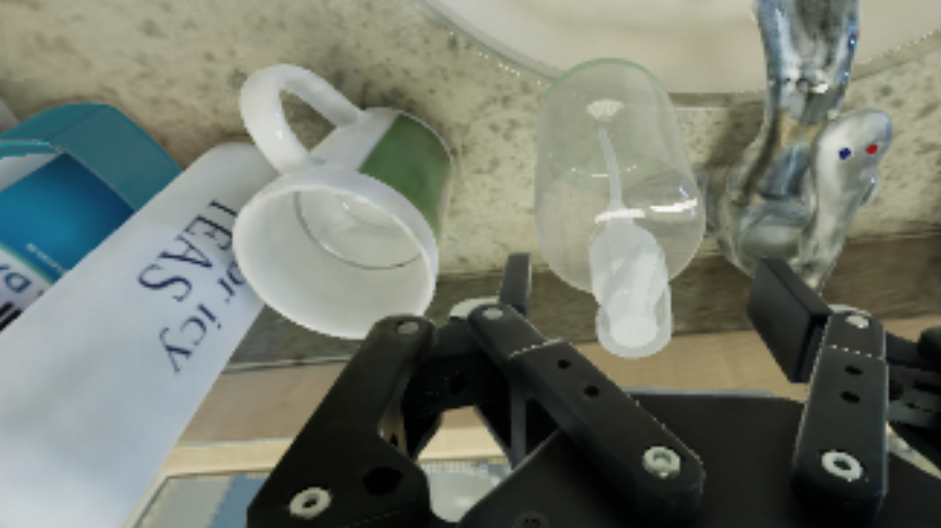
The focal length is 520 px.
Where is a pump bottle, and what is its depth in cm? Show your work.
Location: (617, 239)
Endpoints: (535, 207), (705, 207)
Size in the image = 705 − 535 = 170 px
Physical size ≈ 6.9 cm
Depth = focal length × physical size ÷ size in the image = 520 × 6.9 ÷ 170 = 21.1 cm
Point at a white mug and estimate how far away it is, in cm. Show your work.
Location: (323, 268)
Endpoints: (312, 330), (352, 104)
Size in the image = √((352 − 312)² + (330 − 104)²) = 230 px
Physical size ≈ 11.9 cm
Depth = focal length × physical size ÷ size in the image = 520 × 11.9 ÷ 230 = 26.9 cm
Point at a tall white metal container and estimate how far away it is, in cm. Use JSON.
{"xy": [39, 448], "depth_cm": 16.4}
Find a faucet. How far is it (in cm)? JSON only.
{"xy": [823, 227], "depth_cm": 21.5}
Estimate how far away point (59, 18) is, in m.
0.279
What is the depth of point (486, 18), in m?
0.313
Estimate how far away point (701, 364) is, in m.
0.291
